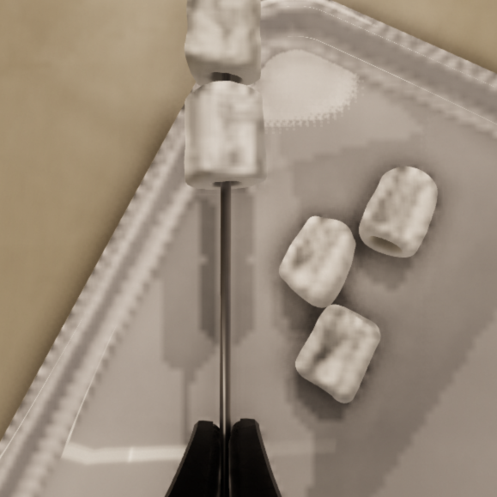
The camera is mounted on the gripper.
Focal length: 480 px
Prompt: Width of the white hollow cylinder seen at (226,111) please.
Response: 1.9 centimeters wide.

